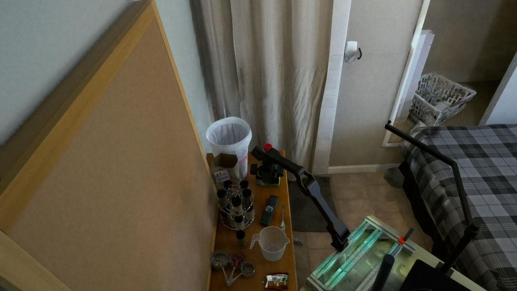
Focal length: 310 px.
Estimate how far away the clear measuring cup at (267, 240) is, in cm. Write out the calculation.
Real span ≈ 14.2 cm
Endpoints: (257, 233), (284, 251)
Apparent span = √((284 − 257)² + (251 − 233)²) = 32 px
Distance from the camera = focal length × real span / apparent span = 310 × 14.2 / 32 = 137.6 cm
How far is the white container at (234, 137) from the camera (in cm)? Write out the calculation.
Real span ≈ 24.3 cm
Endpoints: (206, 135), (250, 139)
Apparent span = √((250 − 206)² + (139 − 135)²) = 44 px
Distance from the camera = focal length × real span / apparent span = 310 × 24.3 / 44 = 171.2 cm
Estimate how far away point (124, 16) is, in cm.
94.0
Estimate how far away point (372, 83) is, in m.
2.410
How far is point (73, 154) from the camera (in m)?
0.584
